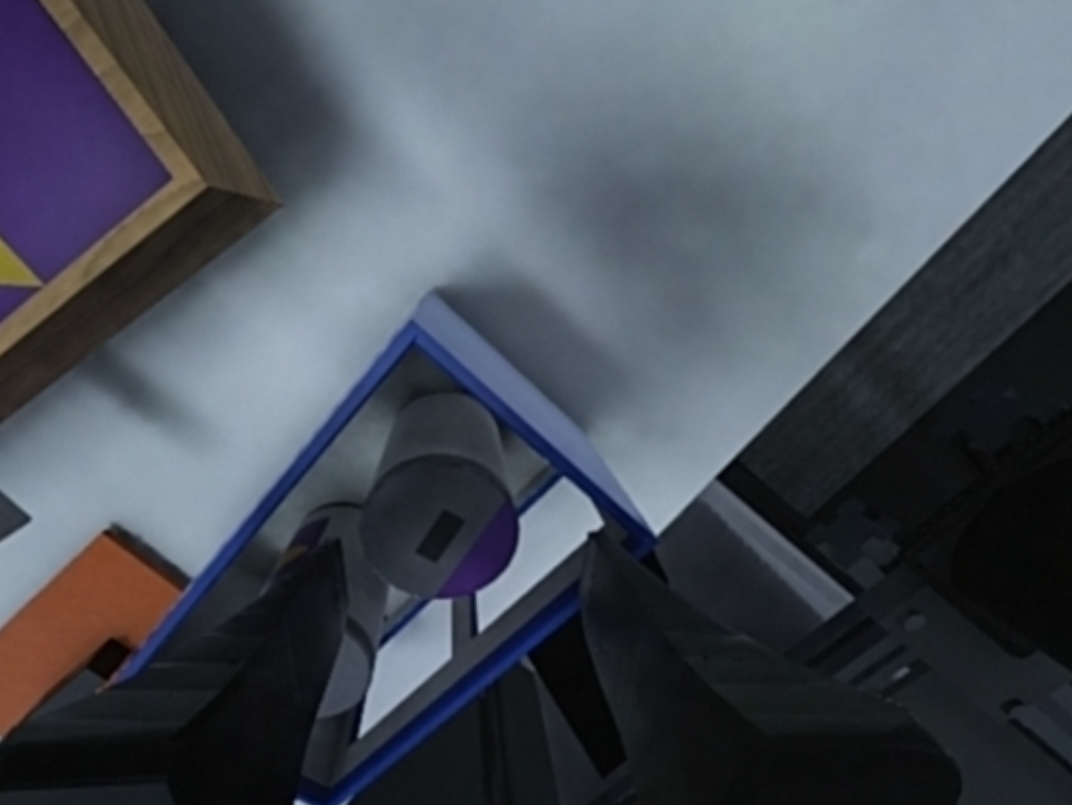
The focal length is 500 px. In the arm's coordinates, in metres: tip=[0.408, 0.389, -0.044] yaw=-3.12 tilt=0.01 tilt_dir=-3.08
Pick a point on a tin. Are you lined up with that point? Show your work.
Tin: at (429, 515)
Spot straight below the gripper: (463, 535)
Gap right in the image ≈ -0.009 m
Gap up in the image ≈ 0.006 m
Image right, in the arm's axes = (cos(yaw), sin(yaw)) = (cos(-3.12), sin(-3.12)) = (-1.000, -0.022)
Image up, in the arm's axes = (-sin(yaw), cos(yaw)) = (0.022, -1.000)
Move = gap right · image right + gap up · image up = -0.009 · (-1.000, -0.022) + 0.006 · (0.022, -1.000) = (0.009, -0.006) m
Goal = tip + move = (0.408, 0.389) + (0.009, -0.006) = (0.417, 0.383) m
Distance to move = √(0.009² + (-0.006)²) = 0.011 m
Lined up (within 0.02 m)? 0.011 < 0.02, so yes
